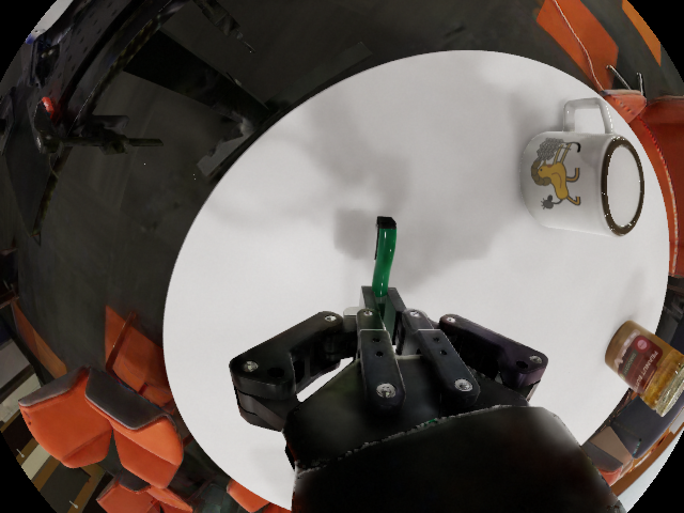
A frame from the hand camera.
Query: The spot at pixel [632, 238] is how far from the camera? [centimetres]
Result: approx. 20.2 cm
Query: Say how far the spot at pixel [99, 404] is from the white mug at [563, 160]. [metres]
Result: approx. 1.247 m
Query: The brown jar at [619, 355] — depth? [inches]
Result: approx. 8.6 in
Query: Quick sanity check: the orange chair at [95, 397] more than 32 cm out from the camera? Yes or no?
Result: yes
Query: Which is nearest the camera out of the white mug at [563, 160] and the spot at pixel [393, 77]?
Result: the white mug at [563, 160]
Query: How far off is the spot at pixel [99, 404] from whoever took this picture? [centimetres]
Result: approx. 54.5 cm
